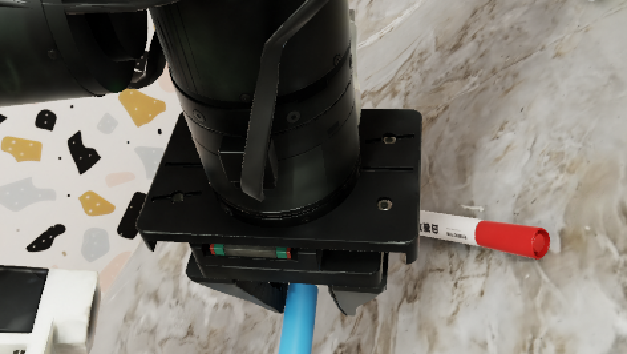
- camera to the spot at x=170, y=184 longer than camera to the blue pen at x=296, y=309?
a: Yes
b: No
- b: No
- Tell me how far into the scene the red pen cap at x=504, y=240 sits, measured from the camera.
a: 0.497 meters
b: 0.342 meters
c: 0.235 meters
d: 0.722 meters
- b: 0.342 meters
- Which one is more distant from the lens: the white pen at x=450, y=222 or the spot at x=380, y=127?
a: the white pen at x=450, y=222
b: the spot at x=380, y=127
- a: the white pen at x=450, y=222
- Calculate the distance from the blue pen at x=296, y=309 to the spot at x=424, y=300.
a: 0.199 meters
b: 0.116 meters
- b: 0.116 meters
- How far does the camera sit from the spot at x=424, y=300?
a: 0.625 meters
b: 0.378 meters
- b: 0.378 meters
